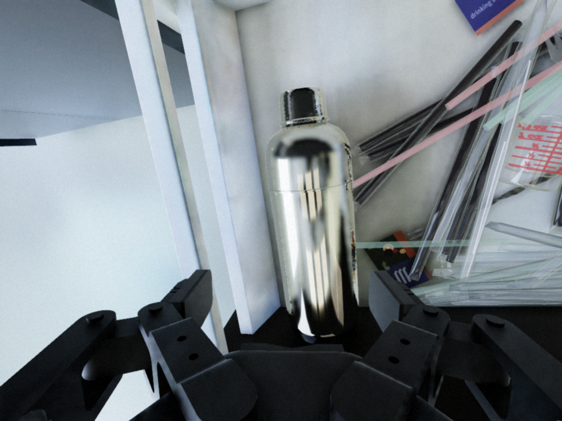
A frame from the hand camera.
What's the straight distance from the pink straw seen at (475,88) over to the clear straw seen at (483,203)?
3.6 inches.
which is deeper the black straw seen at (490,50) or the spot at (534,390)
The black straw seen at (490,50).
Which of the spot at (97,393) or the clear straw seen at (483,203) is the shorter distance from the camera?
The spot at (97,393).
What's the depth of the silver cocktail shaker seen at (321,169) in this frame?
7.8 inches.
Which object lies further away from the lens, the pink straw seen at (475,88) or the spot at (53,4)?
The pink straw seen at (475,88).
